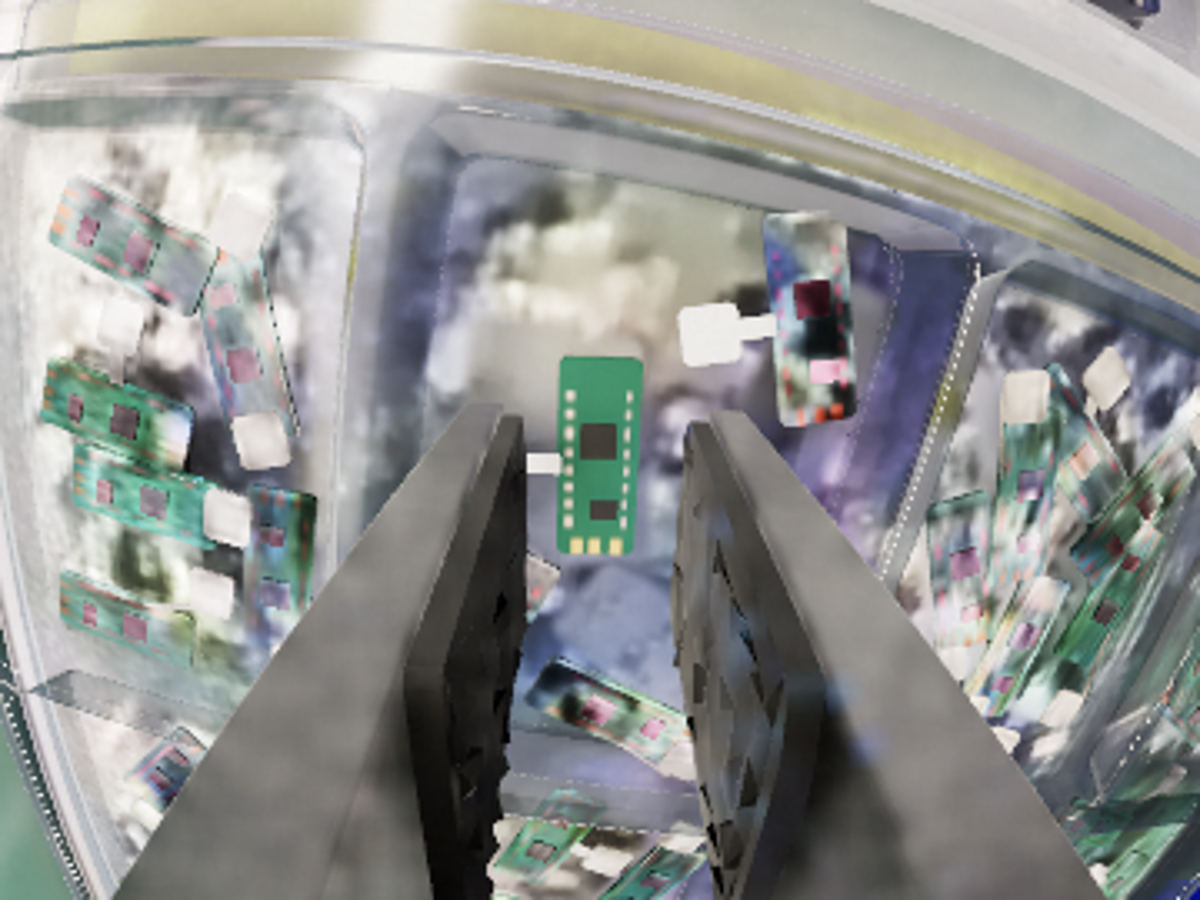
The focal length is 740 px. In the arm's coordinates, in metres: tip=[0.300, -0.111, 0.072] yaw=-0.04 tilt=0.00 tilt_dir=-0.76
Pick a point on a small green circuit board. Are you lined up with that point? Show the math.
Small green circuit board: at (588, 515)
Going straight down, the gripper lands at: (599, 452)
Offset right in the image ≈ -0.001 m
Offset up in the image ≈ -0.009 m
Image right, in the arm's axes = (cos(yaw), sin(yaw)) = (cos(-0.04), sin(-0.04)) = (0.999, -0.040)
Image up, in the arm's axes = (-sin(yaw), cos(yaw)) = (0.040, 0.999)
Move = offset right * image right + offset up * image up = -0.001 * (0.999, -0.040) + (-0.009) * (0.040, 0.999) = (-0.001, -0.009) m
Target = tip + move = (0.300, -0.111) + (-0.001, -0.009) = (0.299, -0.120) m
Length of the move = sqrt((-0.001)^2 + (-0.009)^2) = 0.009 m
Lined up (within 0.02 m)? 0.009 < 0.02, so yes
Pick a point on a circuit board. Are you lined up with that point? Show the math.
Circuit board: at (591, 691)
Going straight down, the gripper lands at: (599, 452)
Offset right in the image ≈ 0.001 m
Offset up in the image ≈ -0.040 m
Image right, in the arm's axes = (cos(yaw), sin(yaw)) = (cos(-0.04), sin(-0.04)) = (0.999, -0.040)
Image up, in the arm's axes = (-sin(yaw), cos(yaw)) = (0.040, 0.999)
Move = offset right * image right + offset up * image up = 0.001 * (0.999, -0.040) + (-0.040) * (0.040, 0.999) = (-0.001, -0.040) m
Target = tip + move = (0.300, -0.111) + (-0.001, -0.040) = (0.299, -0.151) m
Length of the move = sqrt((-0.001)^2 + (-0.040)^2) = 0.040 m
Lined up (within 0.02 m)? 0.040 >= 0.02, so no
